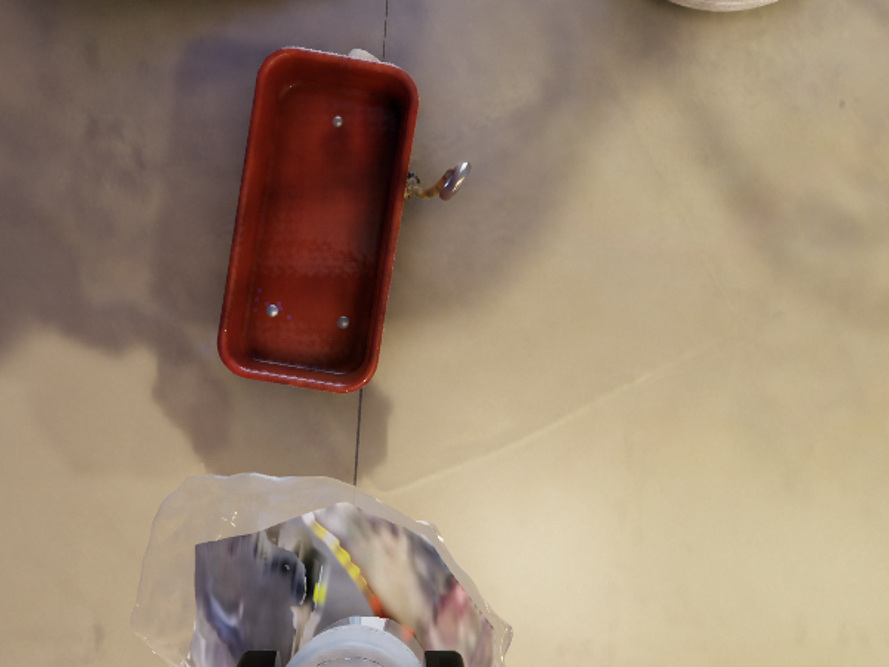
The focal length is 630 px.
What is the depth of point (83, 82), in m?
0.231
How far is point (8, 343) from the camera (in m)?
0.234
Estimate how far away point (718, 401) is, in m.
0.234
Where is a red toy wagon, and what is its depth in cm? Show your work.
Location: (332, 250)
Endpoints: (323, 390), (373, 56)
Size in pixels = sqrt((373 - 323)**2 + (390 - 56)**2) = 338 px
Physical size ~ 10.2 cm
Distance = focal length * physical size / size in pixels = 630 * 10.2 / 338 = 19.0 cm
